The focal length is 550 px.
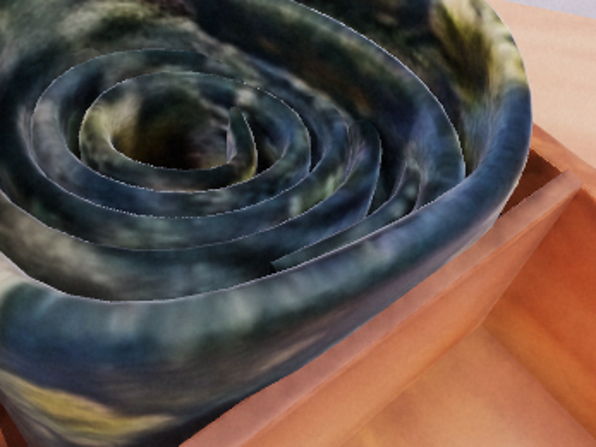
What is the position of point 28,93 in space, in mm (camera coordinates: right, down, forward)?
(-37, -18, 78)

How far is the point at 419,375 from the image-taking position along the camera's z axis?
105 mm

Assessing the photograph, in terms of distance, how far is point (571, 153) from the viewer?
8.5 centimetres

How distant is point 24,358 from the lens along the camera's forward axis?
0.044 meters

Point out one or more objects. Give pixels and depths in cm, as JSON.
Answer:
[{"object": "green blue rolled cloth", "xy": [155, 160], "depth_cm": 9.6}]

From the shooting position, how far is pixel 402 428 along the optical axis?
100 millimetres

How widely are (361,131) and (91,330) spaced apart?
51 mm

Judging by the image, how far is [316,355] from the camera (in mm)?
58

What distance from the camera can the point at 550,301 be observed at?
0.315ft

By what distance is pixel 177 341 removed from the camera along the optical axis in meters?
0.043

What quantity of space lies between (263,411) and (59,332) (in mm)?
21

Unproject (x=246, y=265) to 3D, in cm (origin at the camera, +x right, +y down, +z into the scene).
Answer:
(-0.6, 0.4, 6.4)

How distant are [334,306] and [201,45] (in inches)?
2.18

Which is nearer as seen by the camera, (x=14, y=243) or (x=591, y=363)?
(x=14, y=243)

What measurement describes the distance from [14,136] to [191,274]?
0.031m

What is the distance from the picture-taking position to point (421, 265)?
56 mm
